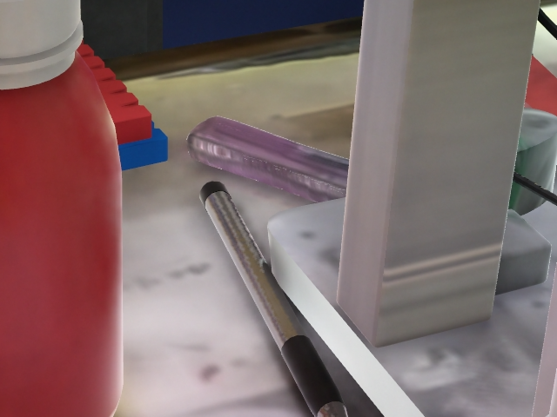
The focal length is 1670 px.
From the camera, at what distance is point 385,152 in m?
0.416

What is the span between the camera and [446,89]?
1.336 ft

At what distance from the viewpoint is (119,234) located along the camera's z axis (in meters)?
0.413

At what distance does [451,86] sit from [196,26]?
6.090 feet

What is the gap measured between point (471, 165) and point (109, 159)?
93 millimetres

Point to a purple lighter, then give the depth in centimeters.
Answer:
[306, 172], 54.1 centimeters

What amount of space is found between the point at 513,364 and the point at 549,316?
0.095m

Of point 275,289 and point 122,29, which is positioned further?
point 122,29

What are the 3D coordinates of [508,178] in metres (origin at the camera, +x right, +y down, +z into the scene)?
(0.059, -0.008, 0.432)

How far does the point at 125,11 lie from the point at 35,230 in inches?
20.12

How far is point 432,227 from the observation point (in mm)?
429

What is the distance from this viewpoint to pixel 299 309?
49.0 centimetres

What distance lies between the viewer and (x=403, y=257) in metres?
0.431

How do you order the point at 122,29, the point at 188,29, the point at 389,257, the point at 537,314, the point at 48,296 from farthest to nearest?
the point at 188,29
the point at 122,29
the point at 537,314
the point at 389,257
the point at 48,296

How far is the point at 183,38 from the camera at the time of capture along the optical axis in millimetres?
2245

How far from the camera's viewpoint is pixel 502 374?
43.8 cm

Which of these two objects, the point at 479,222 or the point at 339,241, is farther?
the point at 339,241

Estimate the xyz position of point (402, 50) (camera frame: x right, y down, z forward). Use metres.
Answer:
(0.029, -0.038, 0.398)
